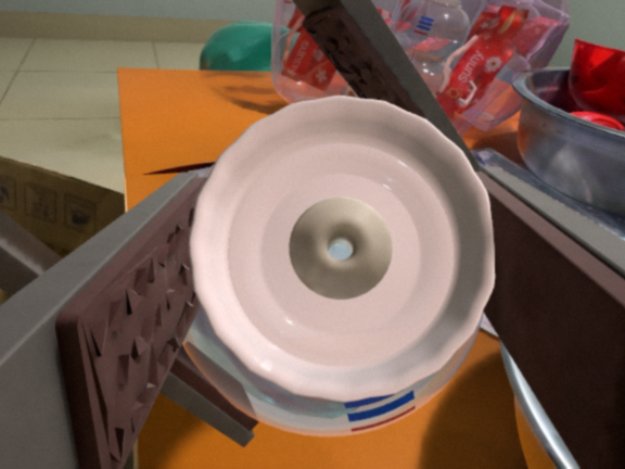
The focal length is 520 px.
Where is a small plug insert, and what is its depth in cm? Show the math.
Pixel: (361, 236)
Edge pixels: (304, 211), (376, 284)
Size in pixels = sqrt((376 - 304)**2 + (284 - 211)**2) = 103 px
Real size ~ 1.7 cm
Depth = focal length * real size / size in pixels = 520 * 1.7 / 103 = 8.6 cm
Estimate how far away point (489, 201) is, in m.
0.079
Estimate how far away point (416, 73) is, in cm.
11.3
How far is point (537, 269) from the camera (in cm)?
6.2
